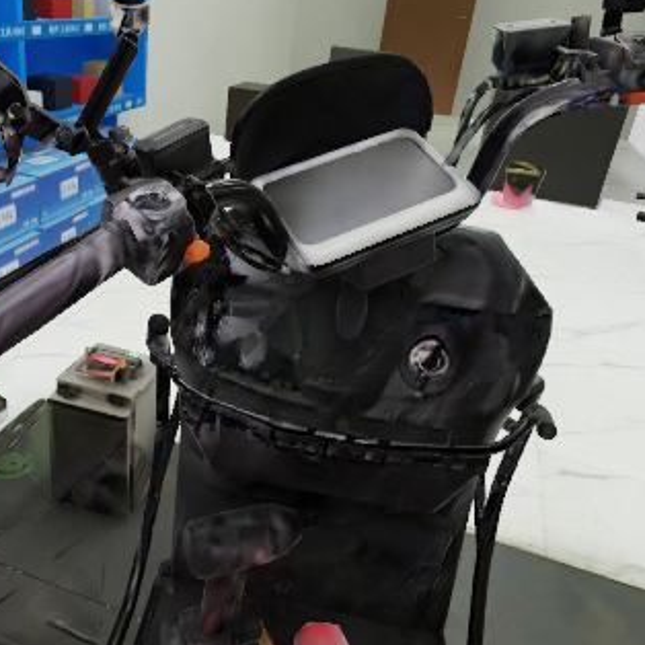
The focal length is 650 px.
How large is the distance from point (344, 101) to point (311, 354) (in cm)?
26.5

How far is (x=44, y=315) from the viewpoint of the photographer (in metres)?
0.357

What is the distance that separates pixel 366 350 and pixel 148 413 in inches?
35.02

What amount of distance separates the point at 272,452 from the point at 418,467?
154 mm

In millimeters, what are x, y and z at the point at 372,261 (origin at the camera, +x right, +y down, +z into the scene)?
(39, -53, 559)

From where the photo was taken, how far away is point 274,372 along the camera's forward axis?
0.712m

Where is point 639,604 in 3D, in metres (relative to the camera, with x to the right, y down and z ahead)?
(0.669, 0.605, 1.556)

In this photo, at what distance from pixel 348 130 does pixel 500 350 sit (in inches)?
10.76

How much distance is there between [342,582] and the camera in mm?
917

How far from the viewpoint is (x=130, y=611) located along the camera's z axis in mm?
889

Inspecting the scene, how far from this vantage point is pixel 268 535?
0.703m

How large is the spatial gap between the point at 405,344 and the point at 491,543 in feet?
1.276

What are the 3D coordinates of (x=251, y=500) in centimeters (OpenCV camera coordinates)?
(-9.7, 22.7, 84.6)

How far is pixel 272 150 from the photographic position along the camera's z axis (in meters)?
0.595

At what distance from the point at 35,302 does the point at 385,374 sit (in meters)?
0.428

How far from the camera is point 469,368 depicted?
2.327ft

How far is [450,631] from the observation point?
4.587 feet

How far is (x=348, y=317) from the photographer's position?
0.674 metres
